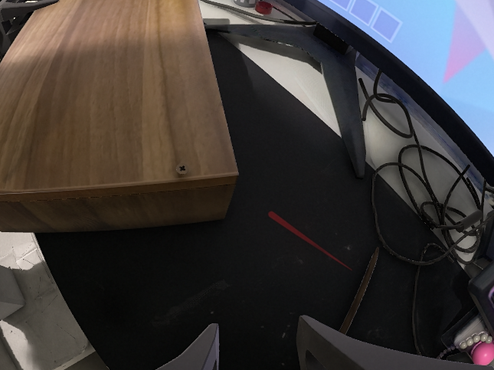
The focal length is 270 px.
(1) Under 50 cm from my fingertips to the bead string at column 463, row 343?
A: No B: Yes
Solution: B
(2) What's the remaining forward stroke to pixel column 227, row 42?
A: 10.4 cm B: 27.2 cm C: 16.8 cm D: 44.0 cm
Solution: B
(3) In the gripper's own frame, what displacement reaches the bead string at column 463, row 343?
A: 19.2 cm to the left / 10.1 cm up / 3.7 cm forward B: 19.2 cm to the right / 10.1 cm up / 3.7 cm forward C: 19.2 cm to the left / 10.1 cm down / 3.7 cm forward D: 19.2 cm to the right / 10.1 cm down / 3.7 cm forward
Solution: D
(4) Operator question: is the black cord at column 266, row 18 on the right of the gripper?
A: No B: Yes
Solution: B
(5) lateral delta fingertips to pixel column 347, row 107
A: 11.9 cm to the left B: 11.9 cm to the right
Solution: B
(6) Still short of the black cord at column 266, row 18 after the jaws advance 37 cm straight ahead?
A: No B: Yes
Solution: A
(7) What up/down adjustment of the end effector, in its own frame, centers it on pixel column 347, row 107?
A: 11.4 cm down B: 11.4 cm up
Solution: B
